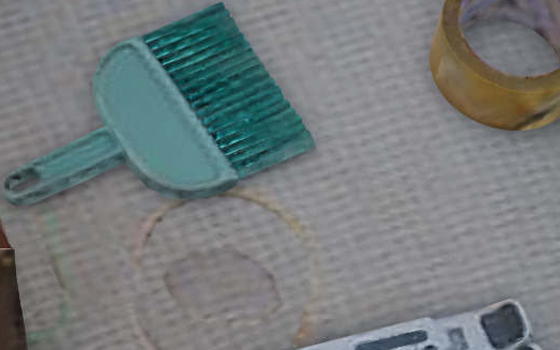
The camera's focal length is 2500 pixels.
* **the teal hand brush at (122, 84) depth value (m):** 1.57
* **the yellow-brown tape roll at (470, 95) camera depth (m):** 1.59
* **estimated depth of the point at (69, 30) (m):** 1.60
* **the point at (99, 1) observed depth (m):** 1.61
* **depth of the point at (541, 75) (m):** 1.58
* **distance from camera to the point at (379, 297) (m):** 1.53
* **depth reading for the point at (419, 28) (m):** 1.64
